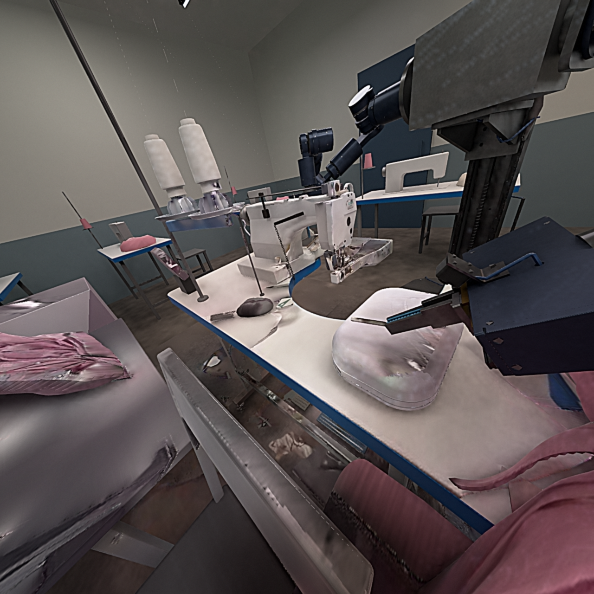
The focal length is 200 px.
sensor-to-thread cone near column 163, row 156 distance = 18 inches
point column 251, row 364 to the white sewing machine near column 274, row 263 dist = 26 inches
the white sewing machine near column 274, row 263 range from camera = 30 inches
the pink fabric near column 83, row 363 to point column 498, row 94 depth separation = 5 inches
point column 165, row 222 distance to camera = 23 inches
closest between point column 451, row 552 and the dark grey oval dome near column 250, row 311 = point column 451, row 552
